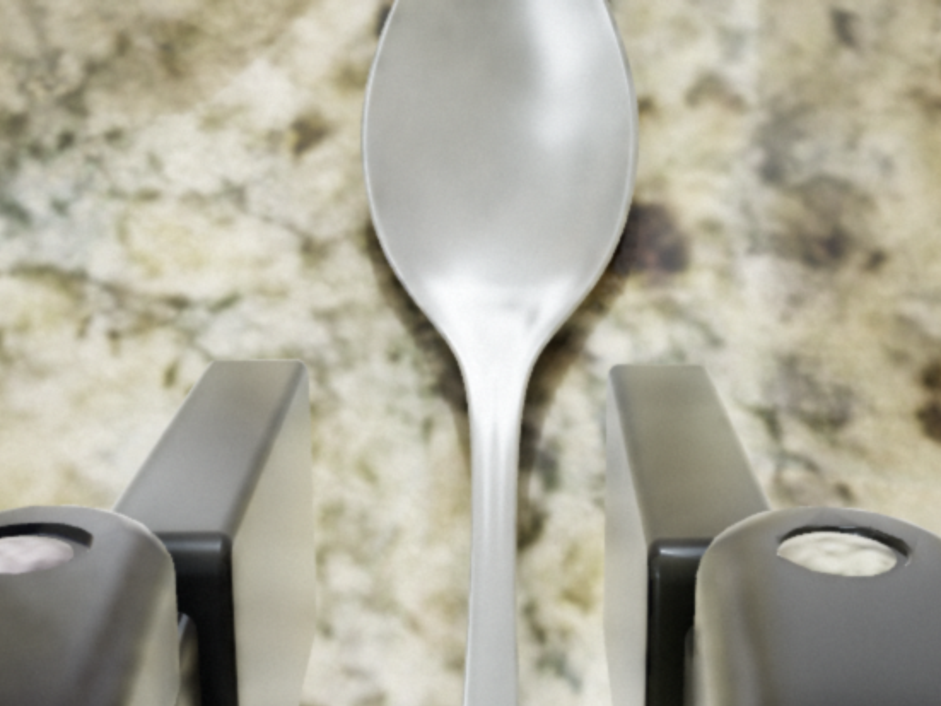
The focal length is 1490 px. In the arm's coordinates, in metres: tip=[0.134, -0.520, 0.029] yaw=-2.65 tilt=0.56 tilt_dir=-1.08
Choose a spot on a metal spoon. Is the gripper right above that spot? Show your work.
Metal spoon: pixel (473, 168)
Spot straight below the gripper: (473, 591)
Offset right in the picture: about -0.001 m
Offset up in the picture: about 0.053 m
Picture right, in the arm's axes = (cos(yaw), sin(yaw)) = (cos(-2.65), sin(-2.65)) = (-0.882, -0.472)
Picture up, in the arm's axes = (-sin(yaw), cos(yaw)) = (0.472, -0.882)
Move = offset right * picture right + offset up * picture up = -0.001 * (-0.882, -0.472) + 0.053 * (0.472, -0.882) = (0.026, -0.046) m
Goal = tip + move = (0.134, -0.520) + (0.026, -0.046) = (0.160, -0.566) m
Length of the move = sqrt(0.026^2 + (-0.046)^2) = 0.053 m
Lined up (within 0.02 m)? 0.053 >= 0.02, so no
